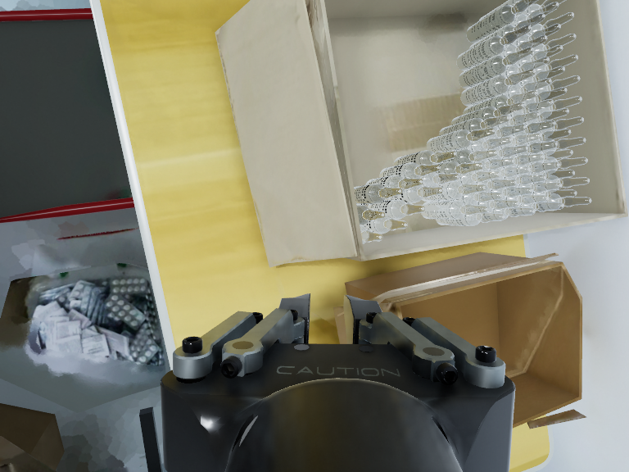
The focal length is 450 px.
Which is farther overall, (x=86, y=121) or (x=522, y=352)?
(x=86, y=121)

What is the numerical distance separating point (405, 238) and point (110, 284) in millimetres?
668

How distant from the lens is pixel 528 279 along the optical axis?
442 millimetres

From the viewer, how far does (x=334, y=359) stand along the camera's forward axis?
0.433 ft

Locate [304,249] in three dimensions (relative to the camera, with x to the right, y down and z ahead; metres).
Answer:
(-0.008, 0.011, 0.355)

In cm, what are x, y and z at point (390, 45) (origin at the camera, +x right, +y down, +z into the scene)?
(7.5, -18.8, 44.9)

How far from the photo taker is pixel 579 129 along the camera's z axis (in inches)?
17.01

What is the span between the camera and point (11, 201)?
0.798 meters

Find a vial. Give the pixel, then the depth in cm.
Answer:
[481, 52], 43.2 cm

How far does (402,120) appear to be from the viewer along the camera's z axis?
45.6 centimetres

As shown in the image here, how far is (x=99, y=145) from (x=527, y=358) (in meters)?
0.775

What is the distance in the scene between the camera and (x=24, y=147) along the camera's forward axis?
80.0 centimetres

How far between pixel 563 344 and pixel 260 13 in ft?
1.262

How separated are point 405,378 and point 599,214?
39.4 centimetres

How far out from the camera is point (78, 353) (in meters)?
0.815

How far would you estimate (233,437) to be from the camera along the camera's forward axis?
9.8 cm

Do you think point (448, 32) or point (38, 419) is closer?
point (448, 32)

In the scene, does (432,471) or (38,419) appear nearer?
(432,471)
